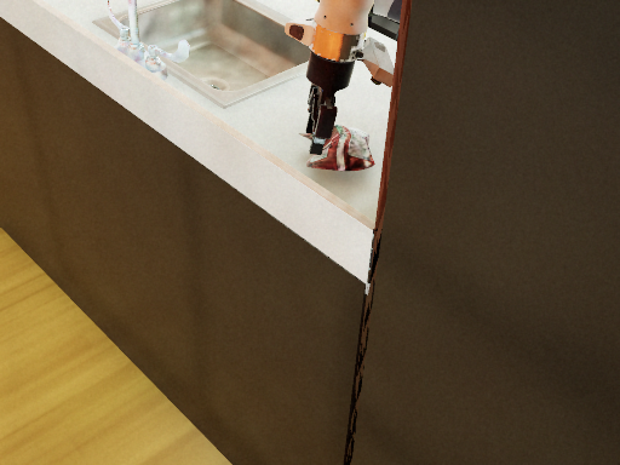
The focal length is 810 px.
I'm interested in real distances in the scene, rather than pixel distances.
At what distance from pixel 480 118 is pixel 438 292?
282 millimetres

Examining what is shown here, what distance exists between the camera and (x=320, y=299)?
1.34 meters

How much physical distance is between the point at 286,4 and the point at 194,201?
2.195ft

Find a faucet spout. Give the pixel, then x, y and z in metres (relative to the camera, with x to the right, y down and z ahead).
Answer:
(133, 19), at (-0.350, -0.422, 1.616)

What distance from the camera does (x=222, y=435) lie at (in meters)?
1.94

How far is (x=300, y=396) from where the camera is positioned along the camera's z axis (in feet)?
5.07

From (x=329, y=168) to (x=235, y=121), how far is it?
26.2 centimetres

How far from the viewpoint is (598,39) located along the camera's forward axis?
77.2cm

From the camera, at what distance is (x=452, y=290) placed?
108.6cm

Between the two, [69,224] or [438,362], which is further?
[69,224]

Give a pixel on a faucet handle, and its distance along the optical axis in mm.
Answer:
(185, 51), 1573 mm

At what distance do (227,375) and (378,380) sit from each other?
537 mm

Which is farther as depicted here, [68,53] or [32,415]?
[32,415]

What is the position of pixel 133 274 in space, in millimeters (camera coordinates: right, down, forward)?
(-415, 98, 1916)

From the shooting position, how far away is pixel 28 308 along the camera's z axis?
233.3 cm

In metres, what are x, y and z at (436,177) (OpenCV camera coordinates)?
(0.158, -0.069, 1.016)

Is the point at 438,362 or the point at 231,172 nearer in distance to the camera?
the point at 438,362

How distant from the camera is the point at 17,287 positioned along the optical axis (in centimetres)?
239.5

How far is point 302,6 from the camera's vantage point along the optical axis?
1.95m
